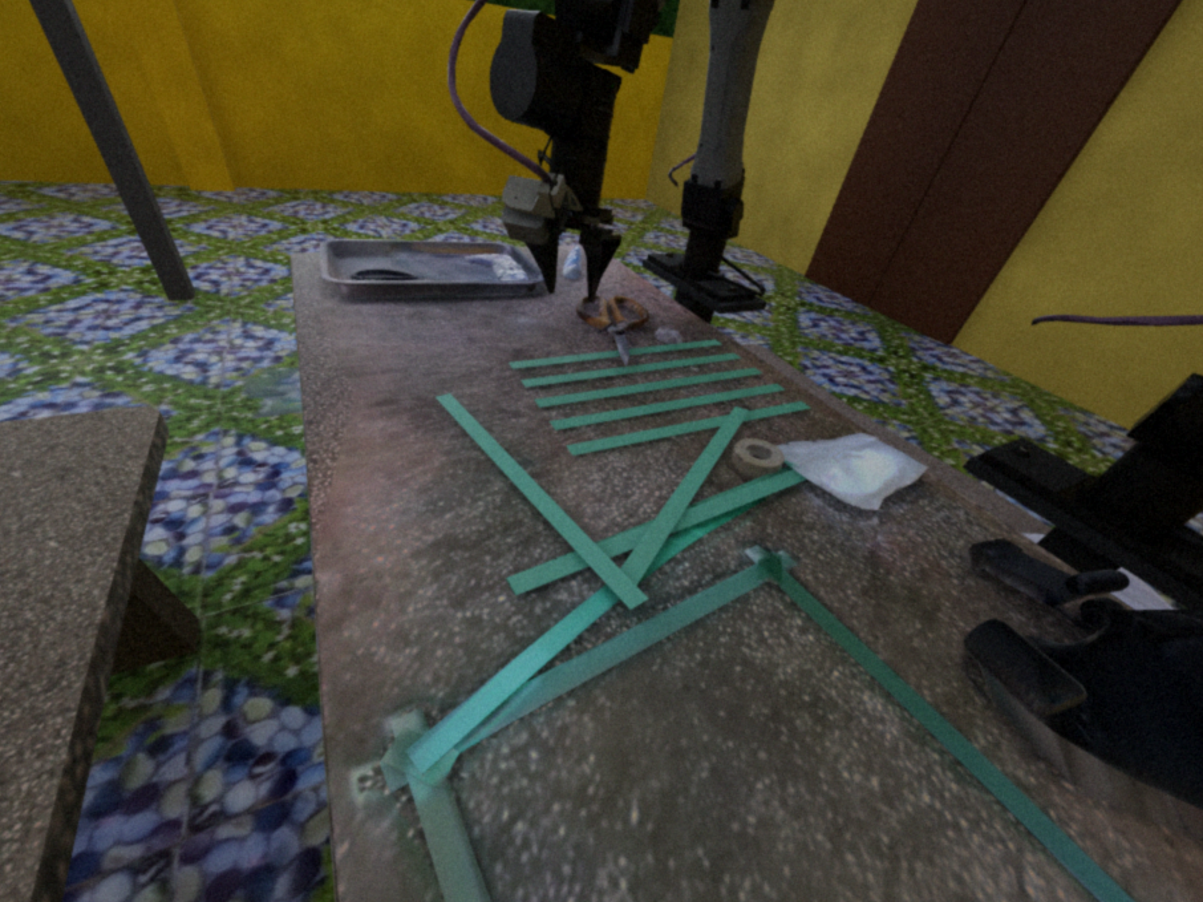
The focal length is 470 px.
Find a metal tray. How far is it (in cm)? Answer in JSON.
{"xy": [348, 258], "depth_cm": 71.5}
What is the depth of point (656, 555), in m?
0.34
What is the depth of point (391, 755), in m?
0.22
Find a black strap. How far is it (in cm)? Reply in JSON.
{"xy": [1186, 745], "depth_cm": 24.5}
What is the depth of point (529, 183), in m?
0.43
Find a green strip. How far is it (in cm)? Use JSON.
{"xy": [667, 517], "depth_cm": 35.7}
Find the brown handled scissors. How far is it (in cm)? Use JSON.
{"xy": [591, 320], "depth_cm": 62.2}
